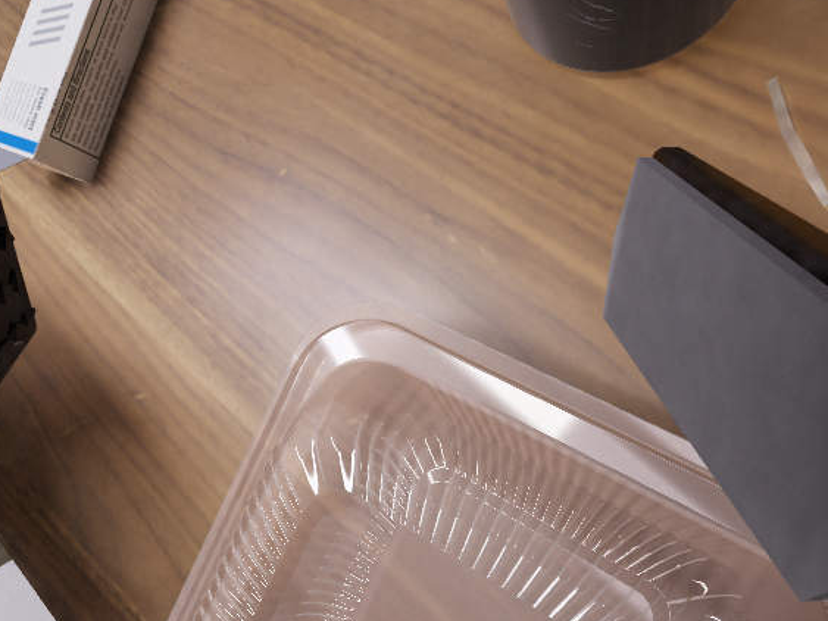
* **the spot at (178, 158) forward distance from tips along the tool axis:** 17.6cm
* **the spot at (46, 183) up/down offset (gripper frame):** Down 6.1cm
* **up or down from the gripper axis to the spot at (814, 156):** Down
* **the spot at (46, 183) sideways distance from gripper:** Left 12.1cm
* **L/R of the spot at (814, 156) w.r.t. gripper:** Right
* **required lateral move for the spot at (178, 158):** Left
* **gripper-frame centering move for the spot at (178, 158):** Left 5.8cm; down 4.3cm
